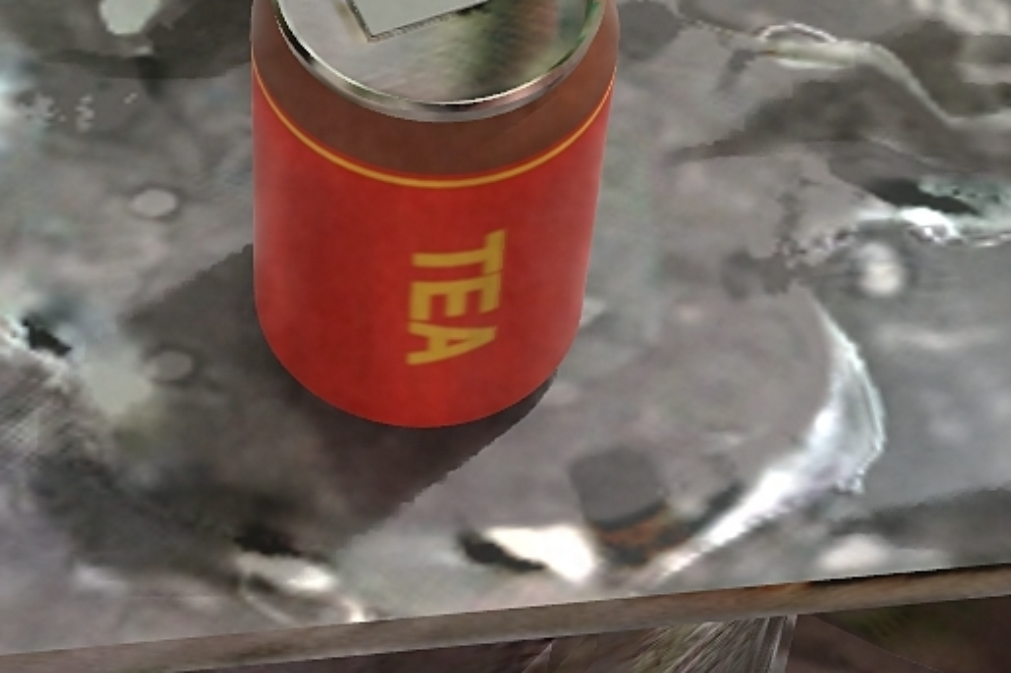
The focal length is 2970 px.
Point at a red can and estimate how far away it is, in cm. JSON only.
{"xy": [387, 12], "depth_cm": 51.6}
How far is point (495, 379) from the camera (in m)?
0.56
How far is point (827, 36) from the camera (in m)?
0.65
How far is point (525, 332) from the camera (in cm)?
55.6
